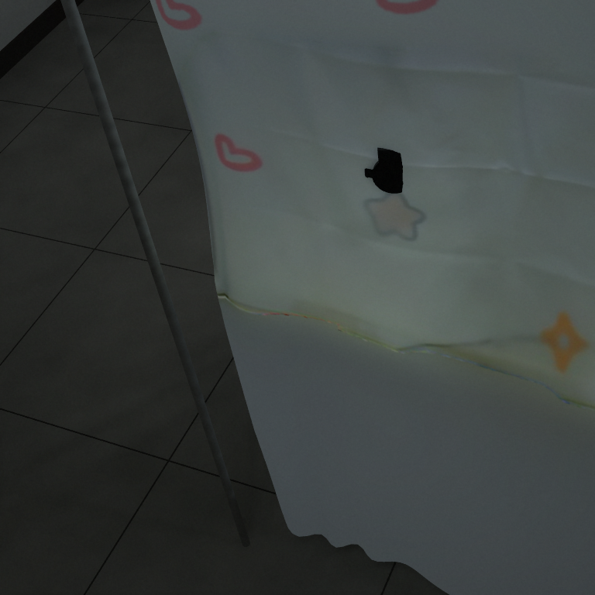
Could you estimate how far point (115,589) is from the camera? Measure in feet. Use a full sentence.
Answer: The camera sees point (115,589) at a depth of 7.2 feet.
Compare point (114,187) with point (64,565): which one is closer to the camera? Use a full sentence.
Answer: Of point (114,187) and point (64,565), the one in front from the camera's view is point (64,565).
Report the point-to-point distance between point (114,187) and point (262,514). Measure in feet. Use a full sentence.
Answer: In the real scene, point (114,187) and point (262,514) are separated by 4.4 feet, point to point.
Find the distance between point (25,365) and point (115,589). Measure in feet. Use a full sentence.
Answer: Point (25,365) and point (115,589) sit about 2.5 feet from each other.
Judging from the image, how far is point (180,313) from point (180,474)? Measure in feet. Use a full sentence.
Answer: A string stretched from point (180,313) to point (180,474) would measure 1.8 feet.
quick check: point (262,514) or point (180,313) closer to cam? Use a full sentence.
Answer: Comparing point (262,514) with point (180,313), the nearer to the camera is point (262,514).
What distance separates point (180,474) from the camera? Measure in feet. Use a full sentence.
Answer: Judging by eye, point (180,474) is 7.8 feet from the camera.
What's the depth to point (25,365)? Measure in feet. Use a full sentence.
Answer: Point (25,365) sits 8.9 feet from the camera.
